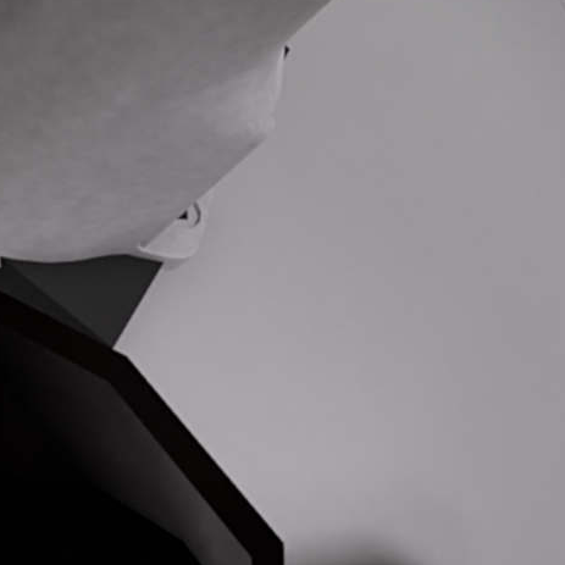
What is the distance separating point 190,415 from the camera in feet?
1.273

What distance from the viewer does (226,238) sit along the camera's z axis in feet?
1.449

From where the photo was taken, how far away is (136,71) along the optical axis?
27.2 centimetres

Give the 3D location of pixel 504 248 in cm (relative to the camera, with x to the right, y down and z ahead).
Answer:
(13.3, -2.0, 59.4)

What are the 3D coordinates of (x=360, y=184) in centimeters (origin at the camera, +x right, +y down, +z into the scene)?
(4.1, -5.1, 52.4)

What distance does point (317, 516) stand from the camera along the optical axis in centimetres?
41.0

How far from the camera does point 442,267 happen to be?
1.782ft

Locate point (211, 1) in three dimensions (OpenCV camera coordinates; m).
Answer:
(-0.018, -0.070, 0.252)

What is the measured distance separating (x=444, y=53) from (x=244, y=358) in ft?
0.999

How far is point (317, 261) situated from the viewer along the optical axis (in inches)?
18.76

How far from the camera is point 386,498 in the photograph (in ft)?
1.450

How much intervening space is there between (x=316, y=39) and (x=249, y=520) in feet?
1.387

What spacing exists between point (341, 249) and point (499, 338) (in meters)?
0.121

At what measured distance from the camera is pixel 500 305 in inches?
22.33

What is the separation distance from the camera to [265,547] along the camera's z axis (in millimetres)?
161
